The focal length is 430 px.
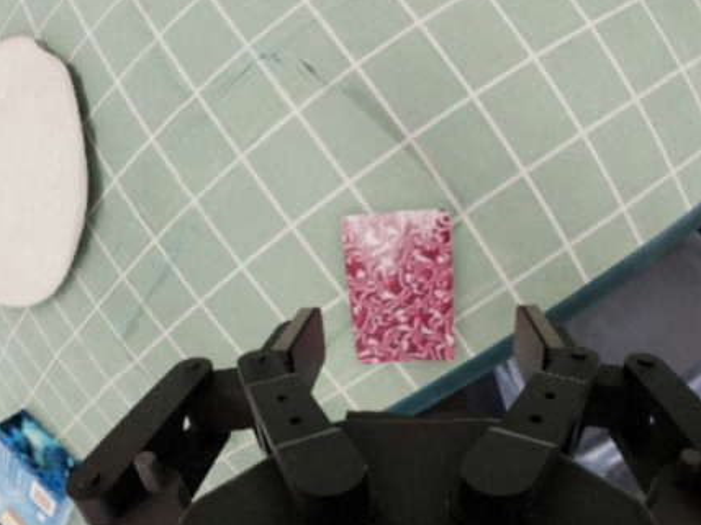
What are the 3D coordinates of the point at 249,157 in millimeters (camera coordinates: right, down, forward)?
(-55, -56, 219)

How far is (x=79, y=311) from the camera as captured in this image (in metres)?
0.268

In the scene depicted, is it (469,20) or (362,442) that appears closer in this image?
(362,442)

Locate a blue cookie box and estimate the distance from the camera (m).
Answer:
[30, 512], 0.292 m

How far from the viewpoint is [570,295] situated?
213mm

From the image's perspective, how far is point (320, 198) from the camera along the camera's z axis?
0.219 metres

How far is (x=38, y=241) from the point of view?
0.255 m

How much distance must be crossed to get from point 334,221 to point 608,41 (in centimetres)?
17.6

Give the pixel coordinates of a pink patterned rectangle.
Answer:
(418, 301)

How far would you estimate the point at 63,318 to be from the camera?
0.273 m

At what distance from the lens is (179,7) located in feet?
0.664

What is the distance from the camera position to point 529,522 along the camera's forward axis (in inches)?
2.08

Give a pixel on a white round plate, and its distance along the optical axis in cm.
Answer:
(5, 139), 24.0 cm

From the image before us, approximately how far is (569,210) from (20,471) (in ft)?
1.570

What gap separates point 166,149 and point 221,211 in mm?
51

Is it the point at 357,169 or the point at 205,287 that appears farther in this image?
the point at 205,287

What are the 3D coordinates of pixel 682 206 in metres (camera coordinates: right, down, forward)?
(0.185, -0.034, 0.186)

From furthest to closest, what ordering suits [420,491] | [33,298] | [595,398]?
1. [33,298]
2. [595,398]
3. [420,491]

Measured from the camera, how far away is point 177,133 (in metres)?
0.222

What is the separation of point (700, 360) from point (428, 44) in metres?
0.328
